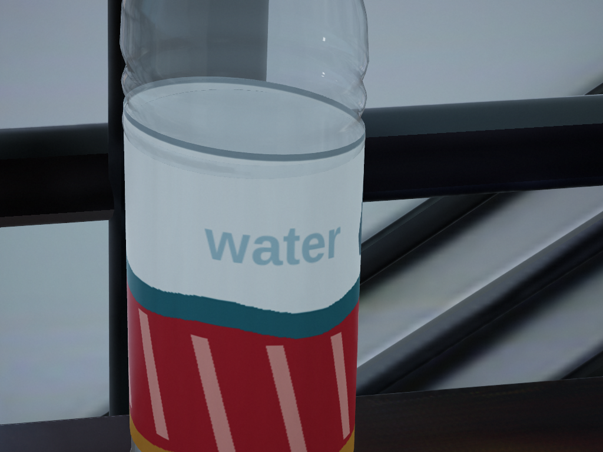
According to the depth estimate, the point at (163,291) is 0.459 m from the camera.
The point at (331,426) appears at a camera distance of 0.480 m.
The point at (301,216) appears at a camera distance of 0.448 m.
